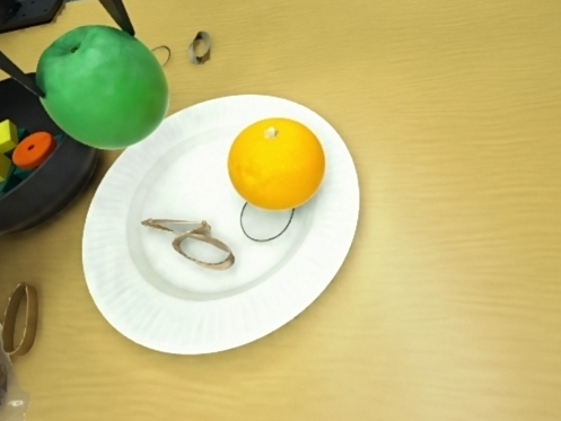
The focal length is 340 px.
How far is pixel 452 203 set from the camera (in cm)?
26.5

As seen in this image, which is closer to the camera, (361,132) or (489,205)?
(489,205)

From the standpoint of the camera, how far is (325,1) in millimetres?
401

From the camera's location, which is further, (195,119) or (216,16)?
(216,16)

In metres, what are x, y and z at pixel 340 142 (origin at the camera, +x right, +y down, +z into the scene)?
(0.049, -0.063, 0.280)

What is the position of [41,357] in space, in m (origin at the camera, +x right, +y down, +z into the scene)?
(-0.175, 0.098, 0.270)

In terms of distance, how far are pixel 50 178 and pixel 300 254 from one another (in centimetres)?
21.0

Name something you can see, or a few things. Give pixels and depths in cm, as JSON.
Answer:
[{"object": "orange fruit", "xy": [274, 156], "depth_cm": 22.9}, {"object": "green apple", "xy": [106, 112], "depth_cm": 19.5}, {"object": "rubber band", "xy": [29, 324], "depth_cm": 27.3}]

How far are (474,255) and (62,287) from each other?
0.314 meters

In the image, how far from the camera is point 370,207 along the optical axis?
10.80 inches

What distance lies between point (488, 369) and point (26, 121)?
0.463 m

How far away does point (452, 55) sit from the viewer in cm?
32.6

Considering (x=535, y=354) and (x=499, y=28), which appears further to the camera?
(x=499, y=28)

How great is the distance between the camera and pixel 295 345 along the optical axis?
0.802 ft

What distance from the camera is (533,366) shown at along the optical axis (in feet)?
0.721

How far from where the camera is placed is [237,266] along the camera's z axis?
271mm

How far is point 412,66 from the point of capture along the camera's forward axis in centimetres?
32.9

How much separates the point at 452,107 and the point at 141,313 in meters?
0.302
